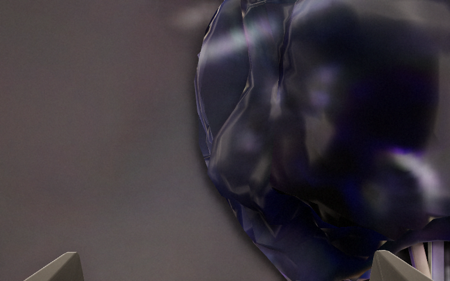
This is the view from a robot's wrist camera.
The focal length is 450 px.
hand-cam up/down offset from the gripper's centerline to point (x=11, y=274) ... 40 mm down.
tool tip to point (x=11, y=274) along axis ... 41 mm.
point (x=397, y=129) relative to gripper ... 63 mm right, 7 mm up, 65 mm forward.
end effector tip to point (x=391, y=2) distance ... 115 mm.
